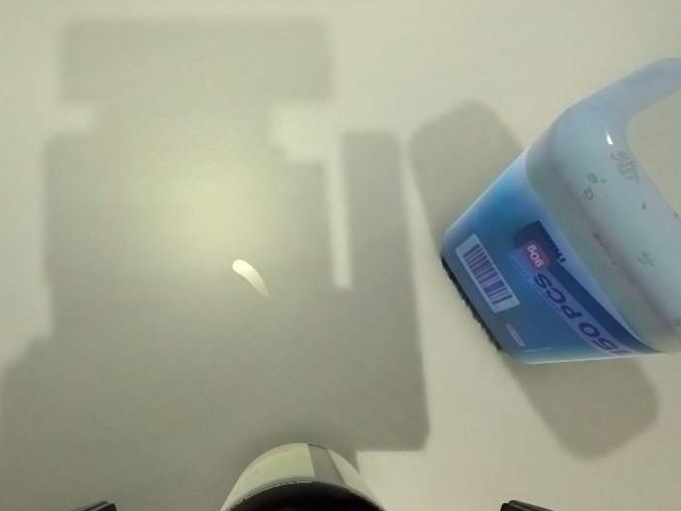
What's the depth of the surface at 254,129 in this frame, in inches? 8.2in
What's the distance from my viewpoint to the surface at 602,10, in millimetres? 237mm
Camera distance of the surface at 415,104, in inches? 8.6in
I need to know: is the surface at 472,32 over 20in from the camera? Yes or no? no
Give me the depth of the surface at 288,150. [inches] 8.2in
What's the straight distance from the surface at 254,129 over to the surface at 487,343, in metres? 0.125m
